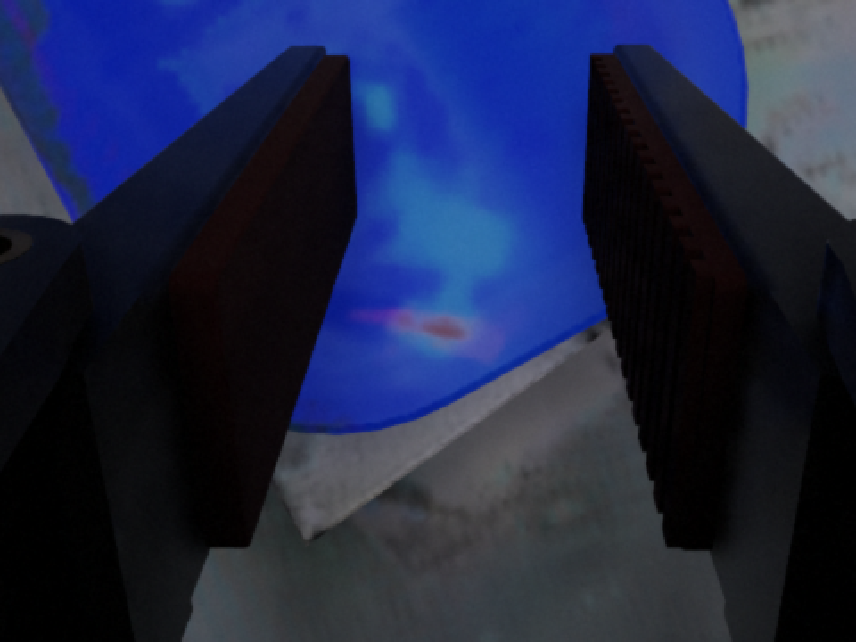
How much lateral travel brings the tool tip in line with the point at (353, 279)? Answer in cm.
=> left: 1.6
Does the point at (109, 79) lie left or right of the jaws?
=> left
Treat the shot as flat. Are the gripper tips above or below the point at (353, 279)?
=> above
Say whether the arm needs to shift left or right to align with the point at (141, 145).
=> left
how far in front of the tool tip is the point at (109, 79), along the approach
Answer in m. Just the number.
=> 0.020
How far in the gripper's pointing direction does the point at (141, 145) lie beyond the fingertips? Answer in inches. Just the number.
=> 0.6
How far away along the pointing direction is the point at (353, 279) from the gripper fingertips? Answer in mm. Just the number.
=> 7
